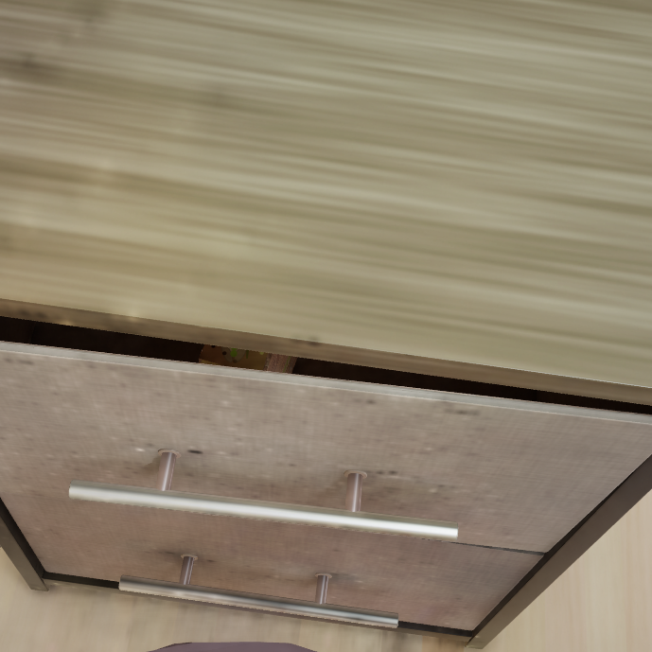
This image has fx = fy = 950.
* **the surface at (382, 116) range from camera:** 17 inches.
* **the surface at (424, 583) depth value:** 26 inches.
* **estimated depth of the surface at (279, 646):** 16 inches.
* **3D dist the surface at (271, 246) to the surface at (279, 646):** 7 inches.
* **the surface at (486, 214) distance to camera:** 17 inches.
